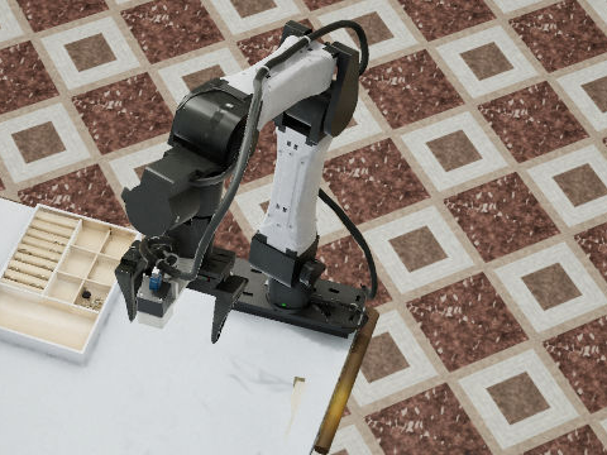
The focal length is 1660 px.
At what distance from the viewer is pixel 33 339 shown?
86.43 inches

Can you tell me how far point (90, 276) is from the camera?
2.286 meters

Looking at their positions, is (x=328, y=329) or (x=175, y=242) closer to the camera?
(x=175, y=242)

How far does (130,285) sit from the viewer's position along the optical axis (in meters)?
1.827

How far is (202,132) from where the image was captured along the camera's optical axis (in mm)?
1731

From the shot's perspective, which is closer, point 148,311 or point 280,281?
point 148,311

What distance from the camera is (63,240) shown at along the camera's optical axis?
90.68 inches

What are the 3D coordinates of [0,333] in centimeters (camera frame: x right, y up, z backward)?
(-40.3, -14.1, -221.1)

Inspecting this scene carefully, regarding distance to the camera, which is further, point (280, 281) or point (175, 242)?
point (280, 281)

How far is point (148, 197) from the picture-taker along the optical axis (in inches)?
67.04

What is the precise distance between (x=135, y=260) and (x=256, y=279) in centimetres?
44.9

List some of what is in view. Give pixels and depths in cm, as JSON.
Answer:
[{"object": "jewelry tray", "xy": [82, 269], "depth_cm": 229.2}]

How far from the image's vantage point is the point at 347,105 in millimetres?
1961

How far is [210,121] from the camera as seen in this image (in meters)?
1.727

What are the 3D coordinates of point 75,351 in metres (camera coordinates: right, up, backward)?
(-0.301, -0.164, -2.185)

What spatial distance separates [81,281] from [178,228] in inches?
20.30

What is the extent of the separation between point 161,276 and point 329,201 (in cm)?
44.5

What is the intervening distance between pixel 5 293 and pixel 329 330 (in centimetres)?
44.4
